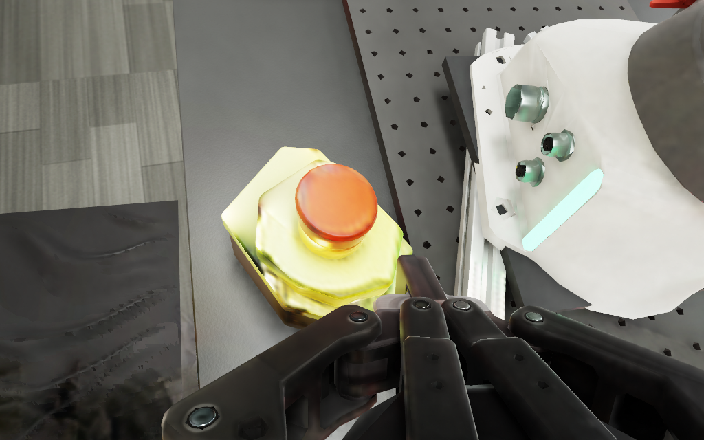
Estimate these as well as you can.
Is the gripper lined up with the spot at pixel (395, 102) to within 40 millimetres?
no
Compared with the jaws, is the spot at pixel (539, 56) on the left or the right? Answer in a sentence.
Relative to my fingers, the spot at pixel (539, 56) is on my right.
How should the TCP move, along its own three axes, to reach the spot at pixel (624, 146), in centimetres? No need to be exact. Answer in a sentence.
In the end effector's own frame, reaching the spot at pixel (624, 146) takes a move of 11 centimetres right, 4 centimetres up and 6 centimetres forward.
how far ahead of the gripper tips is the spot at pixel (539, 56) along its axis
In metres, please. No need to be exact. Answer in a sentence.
Depth-wise, along the approach, the spot at pixel (539, 56) lies in front of the fingers by 0.15 metres.
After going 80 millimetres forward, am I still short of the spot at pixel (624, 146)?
no
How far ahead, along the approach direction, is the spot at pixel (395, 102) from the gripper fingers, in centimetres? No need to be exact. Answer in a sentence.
The fingertips would come level with the spot at pixel (395, 102) after a forward move of 22 centimetres.
